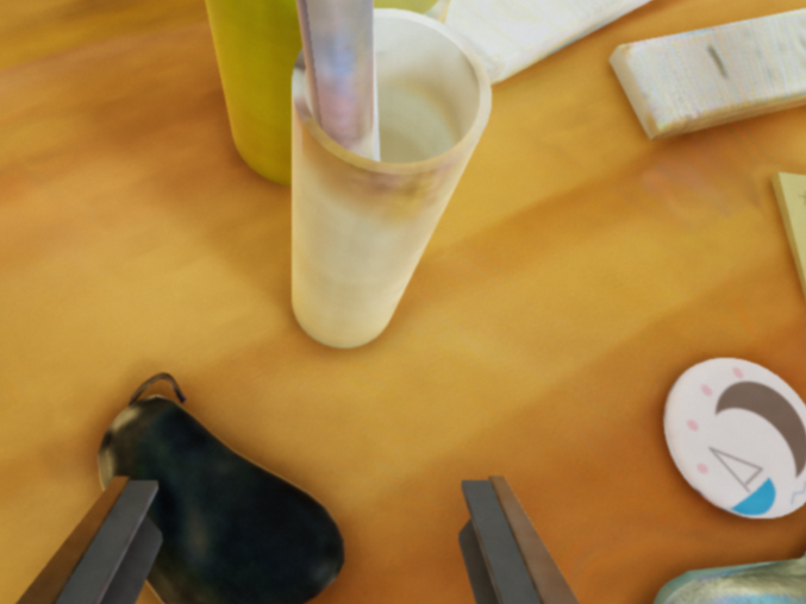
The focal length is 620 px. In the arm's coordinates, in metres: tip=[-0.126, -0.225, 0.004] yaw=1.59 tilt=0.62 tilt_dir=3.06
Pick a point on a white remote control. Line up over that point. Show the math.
White remote control: pixel (498, 1)
Where the gripper would land: (310, 483)
Error right in the picture ~ 0.079 m
Error up in the picture ~ 0.206 m
Picture right, in the arm's axes = (cos(yaw), sin(yaw)) = (cos(1.59), sin(1.59)) = (-0.019, 1.000)
Picture up, in the arm's axes = (-sin(yaw), cos(yaw)) = (-1.000, -0.019)
Move = error right * picture right + error up * picture up = 0.079 * (-0.019, 1.000) + 0.206 * (-1.000, -0.019) = (-0.208, 0.075) m
Goal = tip + move = (-0.126, -0.225) + (-0.208, 0.075) = (-0.334, -0.150) m
Distance to move = sqrt((-0.208)**2 + 0.075**2) = 0.221 m
Lined up already (within 0.02 m)? 0.221 >= 0.02, so no
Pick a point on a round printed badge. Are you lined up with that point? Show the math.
Round printed badge: pixel (755, 459)
Where the gripper would land: (310, 483)
Error right in the picture ~ 0.156 m
Error up in the picture ~ 0.009 m
Picture right, in the arm's axes = (cos(yaw), sin(yaw)) = (cos(1.59), sin(1.59)) = (-0.019, 1.000)
Picture up, in the arm's axes = (-sin(yaw), cos(yaw)) = (-1.000, -0.019)
Move = error right * picture right + error up * picture up = 0.156 * (-0.019, 1.000) + 0.009 * (-1.000, -0.019) = (-0.012, 0.156) m
Goal = tip + move = (-0.126, -0.225) + (-0.012, 0.156) = (-0.138, -0.069) m
Distance to move = sqrt((-0.012)**2 + 0.156**2) = 0.156 m
Lined up (within 0.02 m)? 0.156 >= 0.02, so no
